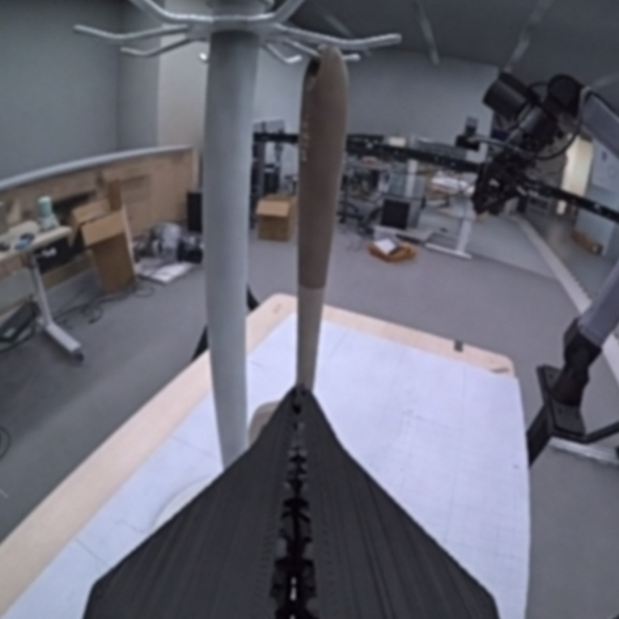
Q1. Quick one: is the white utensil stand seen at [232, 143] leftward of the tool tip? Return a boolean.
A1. true

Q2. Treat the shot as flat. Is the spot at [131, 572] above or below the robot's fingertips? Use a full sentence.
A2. In the shot, the spot at [131, 572] is below the robot's fingertips.

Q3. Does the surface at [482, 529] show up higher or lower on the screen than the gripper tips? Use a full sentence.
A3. The surface at [482, 529] is lower in the 2D image.

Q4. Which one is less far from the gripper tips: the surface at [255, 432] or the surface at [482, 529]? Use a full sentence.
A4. Of the surface at [255, 432] and the surface at [482, 529], the fingers are closer to the surface at [255, 432].

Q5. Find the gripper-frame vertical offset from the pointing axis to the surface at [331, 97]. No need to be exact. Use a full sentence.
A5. The up/down move of the end effector in its own frame that lines it up with the surface at [331, 97] is 3 inches up.

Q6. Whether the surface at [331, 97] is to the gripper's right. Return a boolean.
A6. true

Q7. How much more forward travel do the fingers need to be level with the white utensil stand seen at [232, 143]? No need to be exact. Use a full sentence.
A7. Moving straight along its axis, the tool tip reaches the level of the white utensil stand seen at [232, 143] after 2 inches.

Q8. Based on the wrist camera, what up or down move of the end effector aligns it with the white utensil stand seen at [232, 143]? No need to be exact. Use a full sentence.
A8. Viewed through the wrist-mounted camera, the white utensil stand seen at [232, 143] is displaced vertically from the gripper's boresight by 3 inches up.

